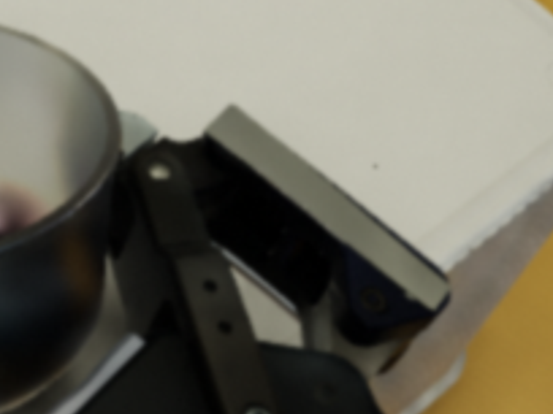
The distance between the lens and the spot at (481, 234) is 33.7 cm.
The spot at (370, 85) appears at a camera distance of 35.5 cm.
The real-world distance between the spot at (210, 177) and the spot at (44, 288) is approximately 5.5 cm.
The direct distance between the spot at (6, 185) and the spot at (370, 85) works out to 12.6 cm.
